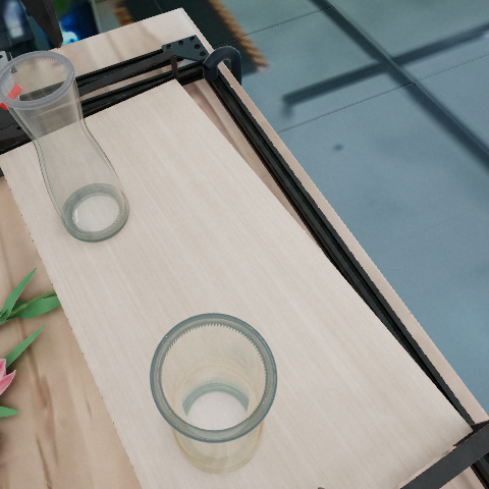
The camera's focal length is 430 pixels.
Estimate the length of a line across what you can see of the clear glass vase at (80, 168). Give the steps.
Real size ≈ 14.5 cm
Endpoints: (21, 55), (115, 235)
Apparent size = √((115 − 21)² + (235 − 55)²) = 203 px
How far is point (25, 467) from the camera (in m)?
0.413
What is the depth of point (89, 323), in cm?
32.4
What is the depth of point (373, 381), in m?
0.290
